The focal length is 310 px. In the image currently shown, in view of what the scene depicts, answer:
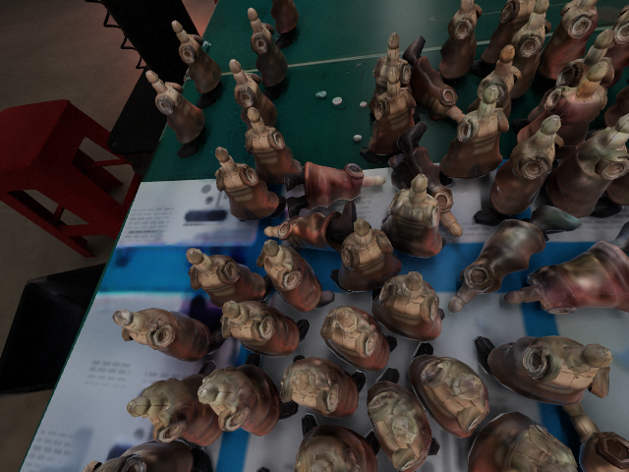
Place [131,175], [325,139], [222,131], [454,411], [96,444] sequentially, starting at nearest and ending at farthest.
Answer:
[454,411] → [96,444] → [325,139] → [222,131] → [131,175]

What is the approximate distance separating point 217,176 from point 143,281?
0.093m

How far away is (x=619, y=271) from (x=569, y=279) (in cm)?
1.9

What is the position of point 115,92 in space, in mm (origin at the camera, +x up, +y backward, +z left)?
(770, -1678, 1072)

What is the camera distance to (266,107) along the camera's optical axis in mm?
218

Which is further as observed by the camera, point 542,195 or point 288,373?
point 542,195

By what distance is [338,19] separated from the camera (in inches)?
11.58

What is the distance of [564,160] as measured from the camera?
0.496 ft

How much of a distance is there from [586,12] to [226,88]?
0.828 feet

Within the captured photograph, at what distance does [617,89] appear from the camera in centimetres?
19.8

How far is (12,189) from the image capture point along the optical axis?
856mm

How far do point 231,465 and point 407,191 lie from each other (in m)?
0.150

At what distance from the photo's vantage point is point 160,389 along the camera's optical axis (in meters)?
0.121

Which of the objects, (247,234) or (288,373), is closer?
(288,373)

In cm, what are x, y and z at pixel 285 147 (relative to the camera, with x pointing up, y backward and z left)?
(5.2, -18.3, 1.7)

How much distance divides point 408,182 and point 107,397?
204 millimetres

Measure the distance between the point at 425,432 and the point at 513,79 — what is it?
17.3 centimetres

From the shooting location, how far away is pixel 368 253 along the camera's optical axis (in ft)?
0.427

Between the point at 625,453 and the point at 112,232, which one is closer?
the point at 625,453

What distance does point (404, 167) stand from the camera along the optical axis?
170 mm

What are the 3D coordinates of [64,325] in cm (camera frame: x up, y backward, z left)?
(-29.1, -100.8, 80.9)

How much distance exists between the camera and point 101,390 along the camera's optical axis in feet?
0.573

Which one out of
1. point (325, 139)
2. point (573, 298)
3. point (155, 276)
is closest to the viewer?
point (573, 298)
